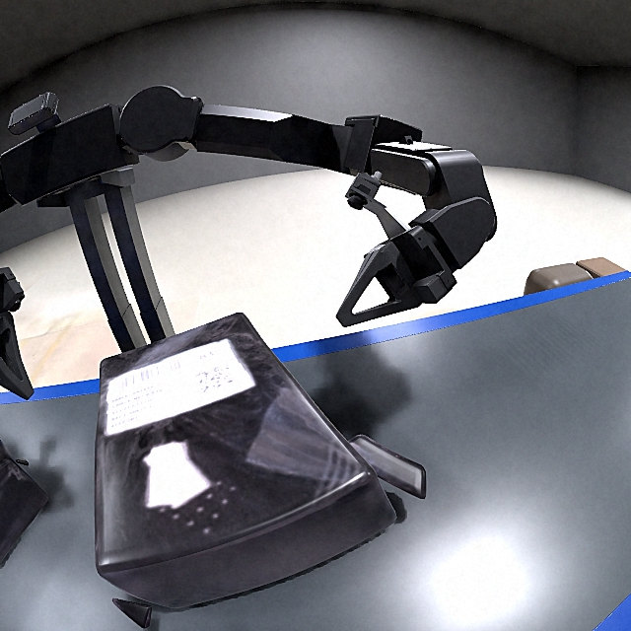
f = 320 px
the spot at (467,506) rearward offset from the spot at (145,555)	122 millimeters
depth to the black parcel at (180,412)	261 millimeters
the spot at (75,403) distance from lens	432 millimeters
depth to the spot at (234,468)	211 millimeters
